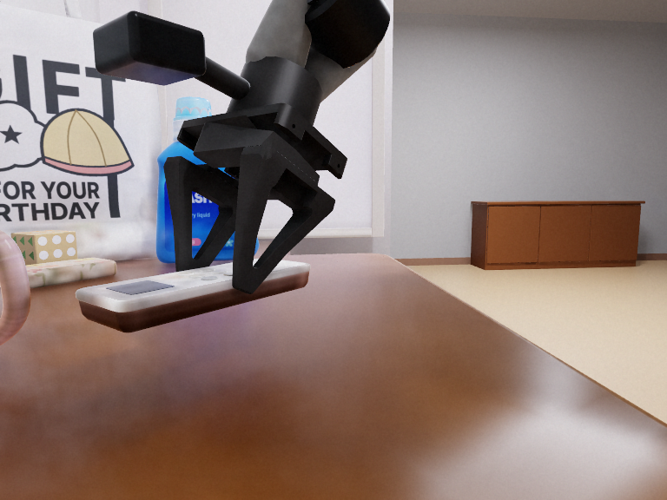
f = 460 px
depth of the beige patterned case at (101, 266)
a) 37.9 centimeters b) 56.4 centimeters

b)

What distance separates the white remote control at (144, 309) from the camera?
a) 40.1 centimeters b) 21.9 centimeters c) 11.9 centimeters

b)

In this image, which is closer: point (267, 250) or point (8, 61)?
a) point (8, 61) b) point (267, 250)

b)

